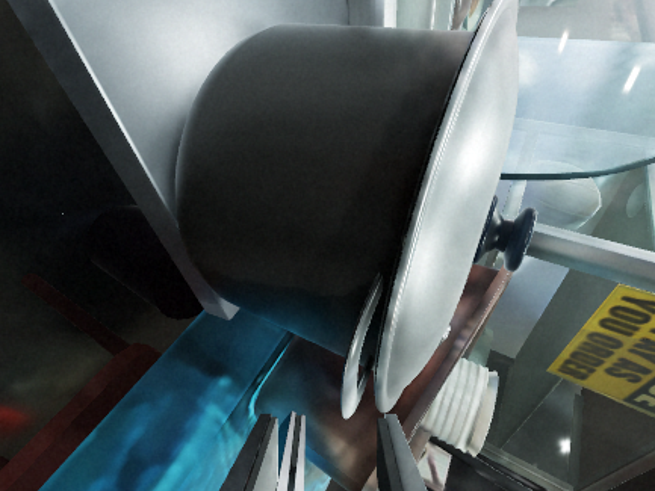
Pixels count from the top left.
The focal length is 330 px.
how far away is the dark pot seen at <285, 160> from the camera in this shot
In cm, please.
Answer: 20.1
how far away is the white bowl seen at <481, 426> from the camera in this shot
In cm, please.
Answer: 54.9
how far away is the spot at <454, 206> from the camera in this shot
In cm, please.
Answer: 16.5
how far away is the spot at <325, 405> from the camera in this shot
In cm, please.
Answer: 38.4
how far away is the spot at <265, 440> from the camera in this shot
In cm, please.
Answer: 10.9
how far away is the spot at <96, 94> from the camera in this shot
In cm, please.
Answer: 21.0
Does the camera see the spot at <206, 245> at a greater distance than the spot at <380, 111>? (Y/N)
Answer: Y.
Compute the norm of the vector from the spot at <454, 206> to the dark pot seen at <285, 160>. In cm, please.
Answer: 10.2
